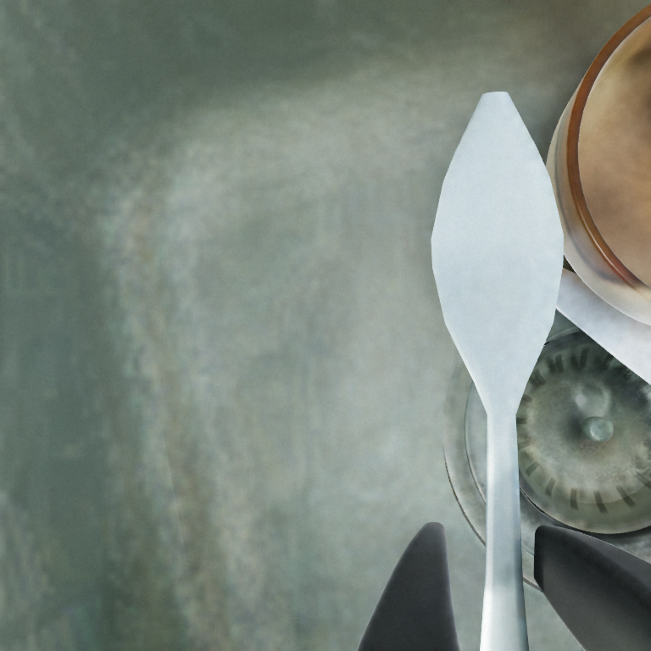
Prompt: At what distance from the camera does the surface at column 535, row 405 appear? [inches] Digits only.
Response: 11.3

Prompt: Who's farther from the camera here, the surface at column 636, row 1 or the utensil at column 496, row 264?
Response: surface at column 636, row 1

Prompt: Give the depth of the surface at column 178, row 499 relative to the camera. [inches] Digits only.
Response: 9.4

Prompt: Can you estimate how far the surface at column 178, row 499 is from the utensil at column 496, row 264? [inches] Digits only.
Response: 5.9

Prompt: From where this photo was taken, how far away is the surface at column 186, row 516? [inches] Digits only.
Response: 9.4

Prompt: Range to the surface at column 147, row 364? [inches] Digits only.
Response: 9.6

